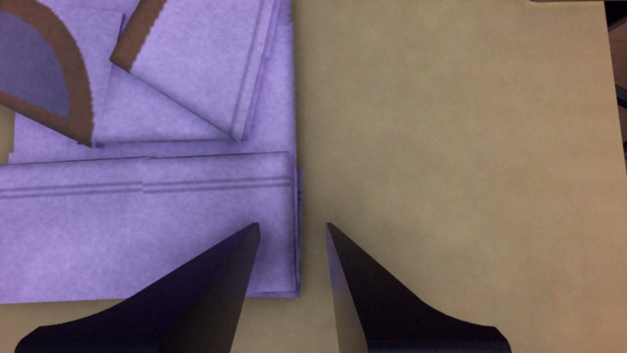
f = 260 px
Question: How far away does the spot at pixel (393, 295) sit from the point where this was shot? No need to be exact.
Answer: 7 centimetres

Question: How far away from the viewer does the spot at pixel (449, 53) sit? No need to be exact.
Answer: 17 centimetres

Question: What distance is the spot at pixel (497, 327) from the camera at? No need to be exact.
Answer: 15 centimetres

Question: How far away from the viewer does the spot at pixel (319, 237) sit? No need to be exact.
Answer: 16 centimetres

Question: camera to the spot at pixel (4, 344) distance pls
No need to be exact.
Answer: 15 centimetres

Question: Depth estimate for the spot at pixel (436, 85), please. No need to be exact.
Answer: 17 centimetres

Question: Roughly how far is the spot at pixel (319, 237) from the spot at pixel (393, 295) in the actual scene? No need to be exact.
Answer: 9 centimetres

